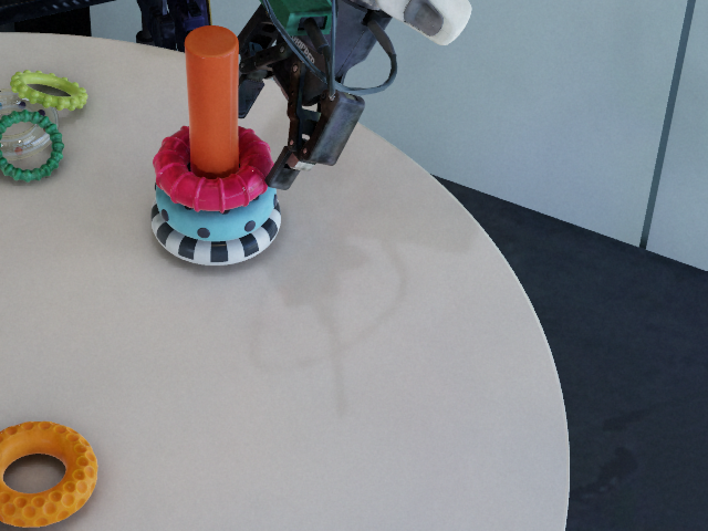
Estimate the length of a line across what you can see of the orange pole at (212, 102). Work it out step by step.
Real size ≈ 3.8 cm
Edge pixels: (188, 102), (237, 102)
Size in pixels = 237 - 188 = 49 px
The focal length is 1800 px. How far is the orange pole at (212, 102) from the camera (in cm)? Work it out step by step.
Distance from the camera = focal length · real size / size in pixels = 1800 · 3.8 / 49 = 139.6 cm
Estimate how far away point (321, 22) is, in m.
1.28
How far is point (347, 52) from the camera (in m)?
1.36
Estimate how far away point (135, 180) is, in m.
1.52
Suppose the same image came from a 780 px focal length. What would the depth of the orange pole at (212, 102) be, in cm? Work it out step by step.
Distance from the camera = focal length · real size / size in pixels = 780 · 3.8 / 49 = 60.5 cm
